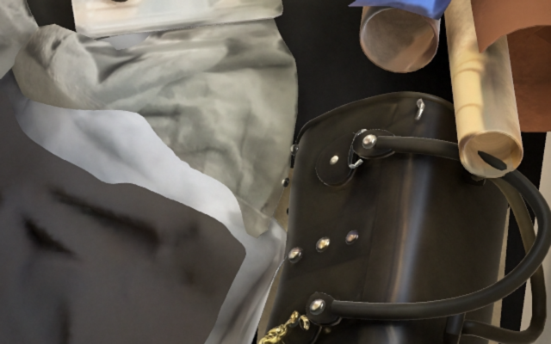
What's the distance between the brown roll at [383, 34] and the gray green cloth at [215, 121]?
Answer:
Roughly 0.6 feet in a straight line.
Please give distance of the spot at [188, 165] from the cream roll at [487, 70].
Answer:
The distance is about 1.0 feet.
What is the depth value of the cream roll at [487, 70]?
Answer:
The cream roll at [487, 70] sits about 5.7 feet away.
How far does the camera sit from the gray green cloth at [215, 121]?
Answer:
Maybe 6.3 feet.
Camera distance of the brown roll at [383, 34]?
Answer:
6.0 feet, roughly.
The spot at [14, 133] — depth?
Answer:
Maybe 6.3 feet.
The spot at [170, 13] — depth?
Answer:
Somewhere near 6.5 feet.
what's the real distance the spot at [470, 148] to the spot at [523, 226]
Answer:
Around 0.3 feet.
